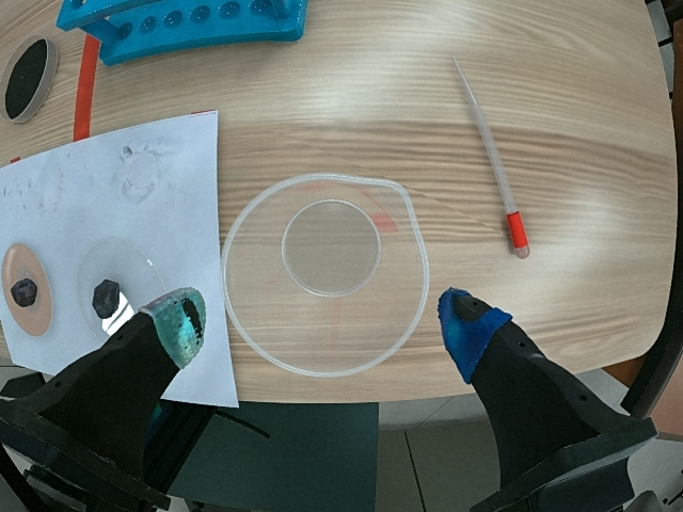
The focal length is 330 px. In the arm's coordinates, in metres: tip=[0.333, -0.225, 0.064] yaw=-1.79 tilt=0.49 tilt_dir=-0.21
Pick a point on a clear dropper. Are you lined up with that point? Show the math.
Clear dropper: at (518, 237)
Spot straight below the gripper: (329, 255)
Offset right in the picture ≈ 0.125 m
Offset up in the picture ≈ 0.013 m
Picture right, in the arm's axes = (cos(yaw), sin(yaw)) = (cos(-1.79), sin(-1.79)) = (-0.217, -0.976)
Picture up, in the arm's axes = (-sin(yaw), cos(yaw)) = (0.976, -0.217)
Move = offset right × picture right + offset up × picture up = 0.125 × (-0.217, -0.976) + 0.013 × (0.976, -0.217) = (-0.014, -0.125) m
Goal = tip + move = (0.333, -0.225) + (-0.014, -0.125) = (0.319, -0.350) m
Length of the move = √((-0.014)² + (-0.125)²) = 0.126 m
Lined up (within 0.02 m)? 0.126 ≥ 0.02, so no
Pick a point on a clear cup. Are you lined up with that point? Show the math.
Clear cup: at (299, 239)
Spot straight below the gripper: (329, 255)
Offset right in the picture ≈ -0.019 m
Offset up in the picture ≈ 0.010 m
Picture right, in the arm's axes = (cos(yaw), sin(yaw)) = (cos(-1.79), sin(-1.79)) = (-0.217, -0.976)
Picture up, in the arm's axes = (-sin(yaw), cos(yaw)) = (0.976, -0.217)
Move = offset right × picture right + offset up × picture up = -0.019 × (-0.217, -0.976) + 0.010 × (0.976, -0.217) = (0.014, 0.016) m
Goal = tip + move = (0.333, -0.225) + (0.014, 0.016) = (0.347, -0.209) m
Length of the move = √(0.014² + 0.016²) = 0.021 m
Lined up (within 0.02 m)? 0.021 ≥ 0.02, so no
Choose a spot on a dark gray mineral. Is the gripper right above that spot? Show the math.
Dark gray mineral: at (107, 294)
Spot straight below the gripper: (329, 255)
Offset right in the picture ≈ -0.158 m
Offset up in the picture ≈ -0.026 m
Picture right, in the arm's axes = (cos(yaw), sin(yaw)) = (cos(-1.79), sin(-1.79)) = (-0.217, -0.976)
Picture up, in the arm's axes = (-sin(yaw), cos(yaw)) = (0.976, -0.217)
Move = offset right × picture right + offset up × picture up = -0.158 × (-0.217, -0.976) + (-0.026) × (0.976, -0.217) = (0.009, 0.160) m
Goal = tip + move = (0.333, -0.225) + (0.009, 0.160) = (0.342, -0.065) m
Length of the move = √(0.009² + 0.160²) = 0.160 m
Lined up (within 0.02 m)? 0.160 ≥ 0.02, so no
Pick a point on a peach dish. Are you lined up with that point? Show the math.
Peach dish: at (32, 318)
Spot straight below the gripper: (329, 255)
Offset right in the picture ≈ -0.292 m
Offset up in the picture ≈ -0.063 m
Picture right, in the arm's axes = (cos(yaw), sin(yaw)) = (cos(-1.79), sin(-1.79)) = (-0.217, -0.976)
Picture up, in the arm's axes = (-sin(yaw), cos(yaw)) = (0.976, -0.217)
Move = offset right × picture right + offset up × picture up = -0.292 × (-0.217, -0.976) + (-0.063) × (0.976, -0.217) = (0.002, 0.299) m
Goal = tip + move = (0.333, -0.225) + (0.002, 0.299) = (0.335, 0.074) m
Length of the move = √(0.002² + 0.299²) = 0.299 m
Lined up (within 0.02 m)? 0.299 ≥ 0.02, so no
